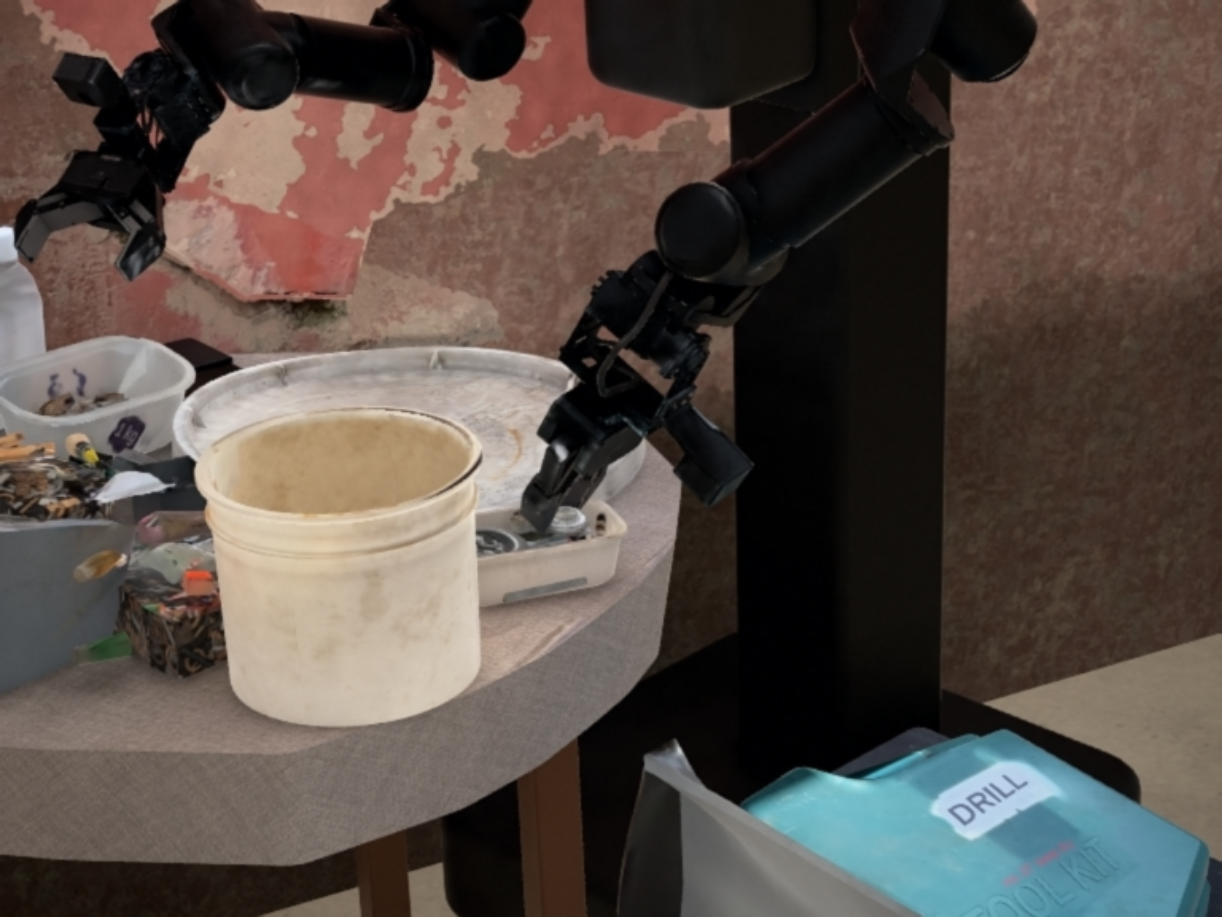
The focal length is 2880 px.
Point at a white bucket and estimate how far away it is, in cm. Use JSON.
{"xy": [373, 534], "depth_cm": 214.5}
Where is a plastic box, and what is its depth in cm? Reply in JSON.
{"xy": [495, 573], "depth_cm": 237.1}
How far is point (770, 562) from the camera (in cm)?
299.7
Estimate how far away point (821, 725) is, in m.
3.022
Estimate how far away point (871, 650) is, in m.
3.006
